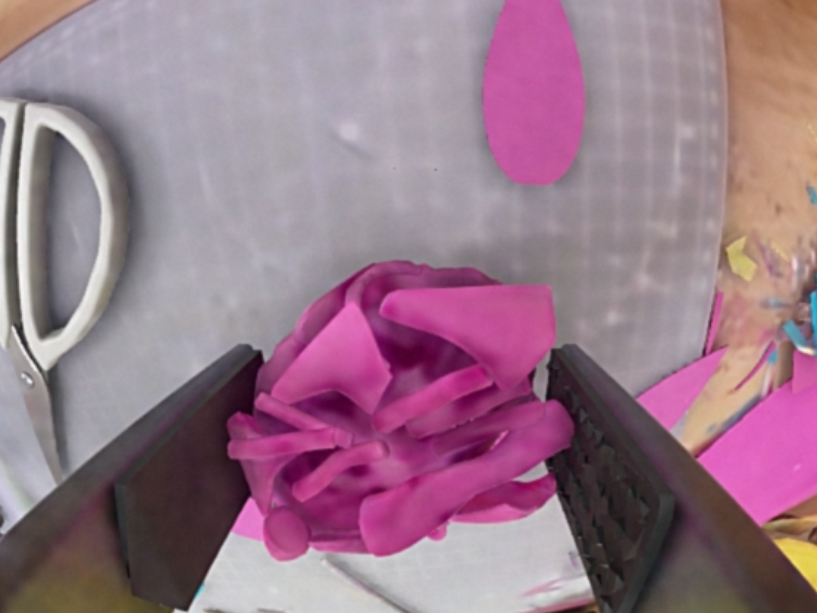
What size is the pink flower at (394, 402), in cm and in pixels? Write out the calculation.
Physical size ~ 4.3 cm
Endpoints: (371, 264), (418, 542)
Size in pixels = sqrt((418 - 371)**2 + (542 - 264)**2) = 282 px
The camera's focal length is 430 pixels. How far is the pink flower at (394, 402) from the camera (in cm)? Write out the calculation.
Depth = focal length * physical size / size in pixels = 430 * 4.3 / 282 = 6.6 cm
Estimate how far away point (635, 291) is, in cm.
12.0
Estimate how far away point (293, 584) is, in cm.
17.5
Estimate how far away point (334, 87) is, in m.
0.089
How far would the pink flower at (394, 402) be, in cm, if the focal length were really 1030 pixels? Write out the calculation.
Depth = focal length * physical size / size in pixels = 1030 * 4.3 / 282 = 15.7 cm
